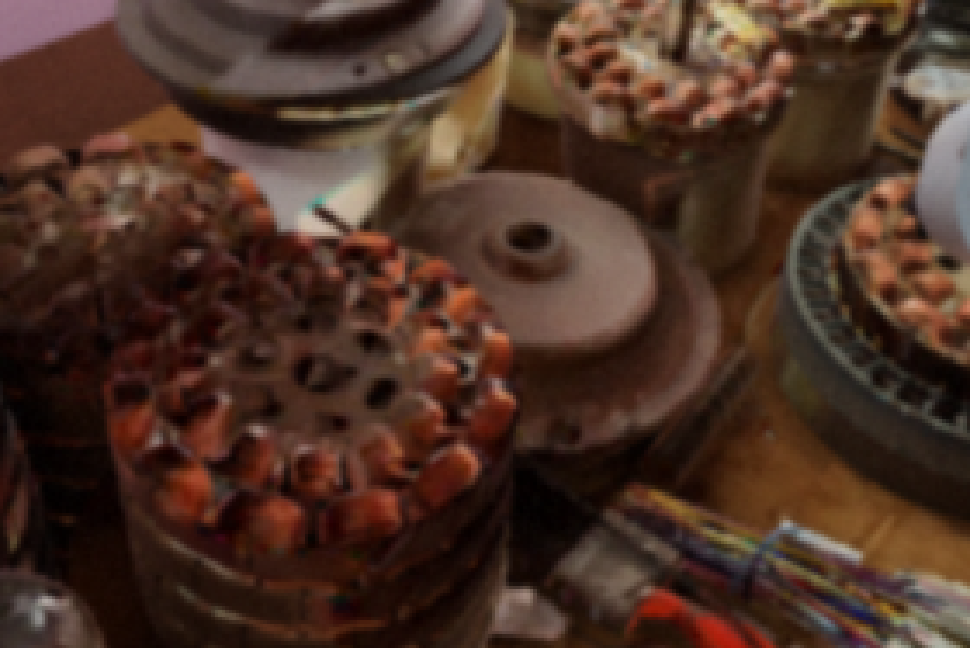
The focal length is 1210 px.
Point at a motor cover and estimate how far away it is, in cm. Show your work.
Location: (334, 32)
Edge pixels: (114, 25), (508, 25)
Span in the image = 508 - 114 = 394 px
True span ≈ 16.5 cm
Depth = focal length × true span / span in the image = 1210 × 16.5 / 394 = 50.7 cm
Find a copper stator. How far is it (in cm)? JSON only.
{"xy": [635, 95], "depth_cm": 55.9}
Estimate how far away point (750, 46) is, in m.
0.583
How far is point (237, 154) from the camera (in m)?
0.527
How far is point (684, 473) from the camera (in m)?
0.500
